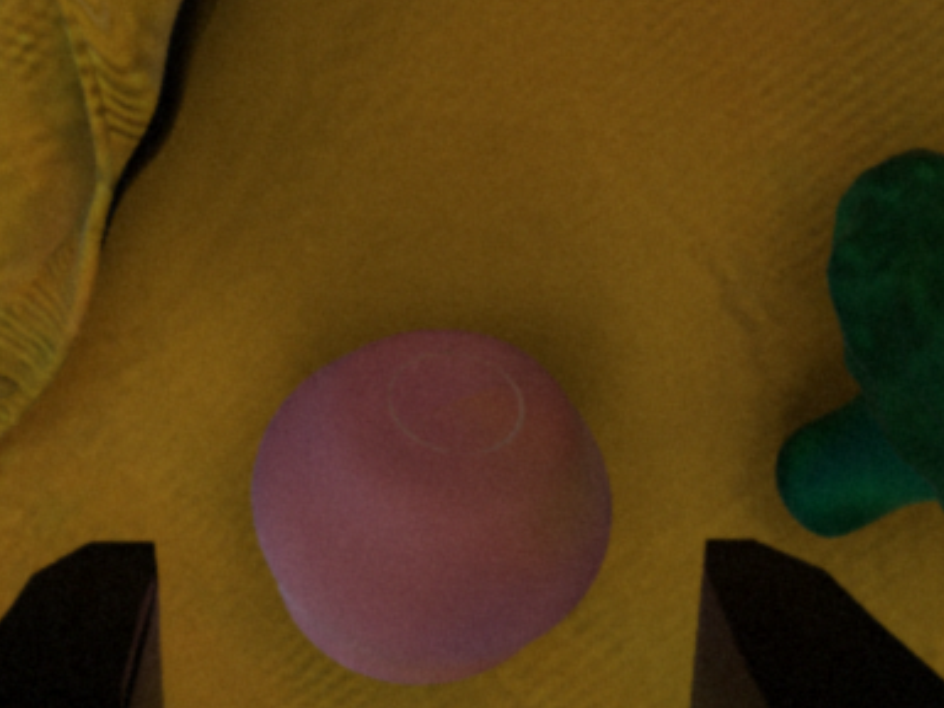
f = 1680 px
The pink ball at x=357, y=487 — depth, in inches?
7.3 inches, roughly.
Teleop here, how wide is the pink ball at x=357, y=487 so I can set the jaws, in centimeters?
About 4.0 centimeters.
